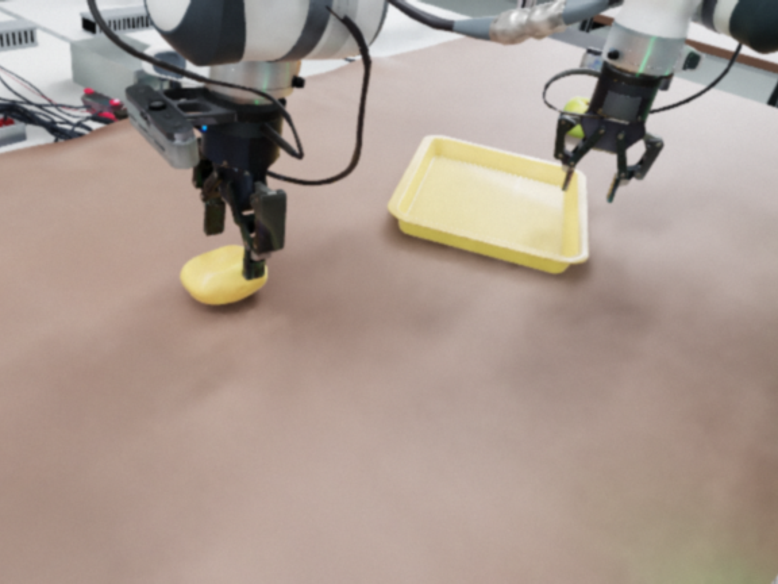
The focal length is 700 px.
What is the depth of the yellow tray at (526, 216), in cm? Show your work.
Physical size ≈ 26.4 cm
Edge pixels: (401, 179), (587, 226)
Size in the image = √((587 − 401)² + (226 − 179)²) = 192 px
Distance = focal length × physical size ÷ size in the image = 700 × 26.4 ÷ 192 = 96.2 cm
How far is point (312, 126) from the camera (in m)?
1.213
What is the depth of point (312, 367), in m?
0.690
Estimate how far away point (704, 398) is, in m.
0.741
